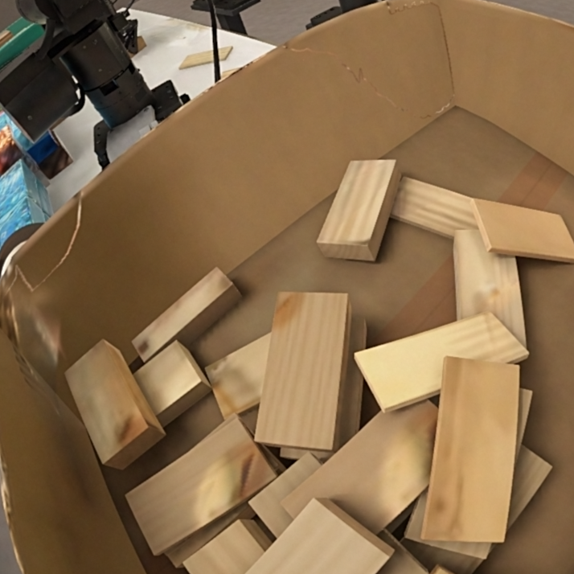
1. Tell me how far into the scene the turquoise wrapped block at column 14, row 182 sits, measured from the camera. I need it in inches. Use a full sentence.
The camera sees the turquoise wrapped block at column 14, row 182 at a depth of 20.0 inches.
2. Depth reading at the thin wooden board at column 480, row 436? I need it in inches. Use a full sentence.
The z-distance from the camera to the thin wooden board at column 480, row 436 is 7.8 inches.
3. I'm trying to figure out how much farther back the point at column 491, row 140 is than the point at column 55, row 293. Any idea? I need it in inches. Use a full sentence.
The camera's distance to the point at column 491, row 140 is greater than its distance to the point at column 55, row 293 by 3.0 inches.
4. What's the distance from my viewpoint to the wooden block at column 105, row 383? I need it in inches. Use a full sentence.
The camera's distance to the wooden block at column 105, row 383 comes out to 11.6 inches.
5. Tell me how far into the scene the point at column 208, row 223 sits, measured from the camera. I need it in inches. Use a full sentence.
The z-distance from the camera to the point at column 208, row 223 is 13.7 inches.
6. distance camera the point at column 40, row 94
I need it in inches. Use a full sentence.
The z-distance from the camera to the point at column 40, row 94 is 11.5 inches.
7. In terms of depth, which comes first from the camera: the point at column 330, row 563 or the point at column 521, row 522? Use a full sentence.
In the depth comparison of the point at column 330, row 563 and the point at column 521, row 522, the closer one is the point at column 330, row 563.
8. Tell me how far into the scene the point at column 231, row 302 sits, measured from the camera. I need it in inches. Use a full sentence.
The camera's distance to the point at column 231, row 302 comes out to 13.8 inches.
